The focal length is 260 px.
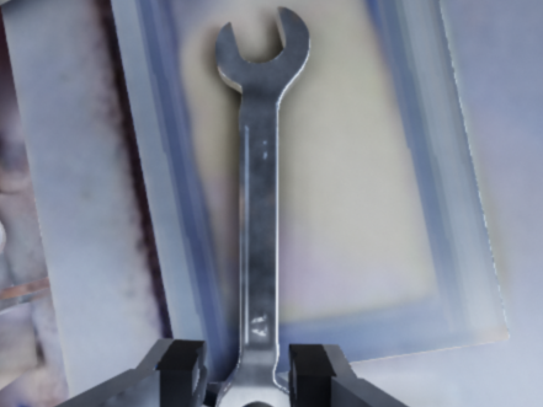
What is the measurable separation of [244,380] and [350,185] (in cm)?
9.1

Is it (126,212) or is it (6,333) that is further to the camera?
(6,333)

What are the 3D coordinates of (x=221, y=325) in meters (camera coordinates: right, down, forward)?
(-0.023, 0.053, 0.108)

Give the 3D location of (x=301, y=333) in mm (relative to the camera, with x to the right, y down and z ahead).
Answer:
(12, 56, 110)

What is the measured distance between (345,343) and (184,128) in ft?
0.380

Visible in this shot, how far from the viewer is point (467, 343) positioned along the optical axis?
113mm

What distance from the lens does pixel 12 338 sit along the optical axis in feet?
0.862

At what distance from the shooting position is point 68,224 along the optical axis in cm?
11.4

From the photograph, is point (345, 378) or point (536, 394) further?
point (536, 394)

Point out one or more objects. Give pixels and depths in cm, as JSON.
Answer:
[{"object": "silver wrench", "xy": [264, 91], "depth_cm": 10.4}]

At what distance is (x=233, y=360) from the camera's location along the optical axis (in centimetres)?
10.8

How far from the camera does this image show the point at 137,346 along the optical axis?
0.374 feet

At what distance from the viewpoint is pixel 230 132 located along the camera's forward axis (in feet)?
0.363

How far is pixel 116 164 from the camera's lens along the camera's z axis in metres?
0.116

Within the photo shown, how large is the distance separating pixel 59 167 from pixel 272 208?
0.105m

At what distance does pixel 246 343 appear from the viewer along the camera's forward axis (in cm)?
10.2
